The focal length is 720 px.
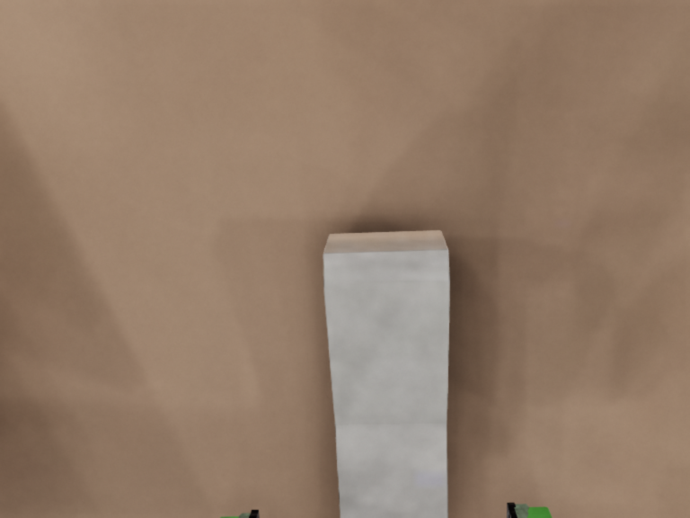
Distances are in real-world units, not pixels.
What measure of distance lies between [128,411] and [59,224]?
0.165 ft

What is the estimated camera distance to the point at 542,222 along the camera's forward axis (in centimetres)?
16.5

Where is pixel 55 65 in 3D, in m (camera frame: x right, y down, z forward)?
(-0.065, -0.043, 0.161)

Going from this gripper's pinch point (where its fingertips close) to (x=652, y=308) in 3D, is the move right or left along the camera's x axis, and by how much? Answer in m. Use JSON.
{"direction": "right", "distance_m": 0.064}

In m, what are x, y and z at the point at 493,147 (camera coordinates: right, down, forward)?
(0.033, -0.025, 0.161)

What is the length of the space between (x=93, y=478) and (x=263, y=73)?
0.114m

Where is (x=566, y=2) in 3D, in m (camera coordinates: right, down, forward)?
(0.047, -0.054, 0.152)

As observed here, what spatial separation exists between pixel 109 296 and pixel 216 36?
0.067 metres

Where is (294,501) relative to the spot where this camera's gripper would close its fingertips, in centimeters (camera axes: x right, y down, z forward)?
(-2.1, 0.2, 3.7)

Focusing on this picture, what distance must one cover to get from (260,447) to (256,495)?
1.4 cm

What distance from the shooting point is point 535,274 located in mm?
168

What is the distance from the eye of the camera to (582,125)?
0.159 meters

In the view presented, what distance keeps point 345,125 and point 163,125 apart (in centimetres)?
4.1

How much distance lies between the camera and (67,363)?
18.0cm

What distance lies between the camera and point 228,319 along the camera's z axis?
0.175m

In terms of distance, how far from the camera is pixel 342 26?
0.511ft

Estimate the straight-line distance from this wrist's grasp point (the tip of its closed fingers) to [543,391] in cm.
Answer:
5.6

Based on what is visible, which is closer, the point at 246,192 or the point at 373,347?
the point at 373,347

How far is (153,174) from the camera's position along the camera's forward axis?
166mm

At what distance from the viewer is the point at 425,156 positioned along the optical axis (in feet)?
0.533

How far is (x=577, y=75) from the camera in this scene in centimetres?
15.6

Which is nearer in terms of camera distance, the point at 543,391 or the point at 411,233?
the point at 411,233

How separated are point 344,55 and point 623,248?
0.078 meters

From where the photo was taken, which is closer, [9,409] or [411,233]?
[411,233]
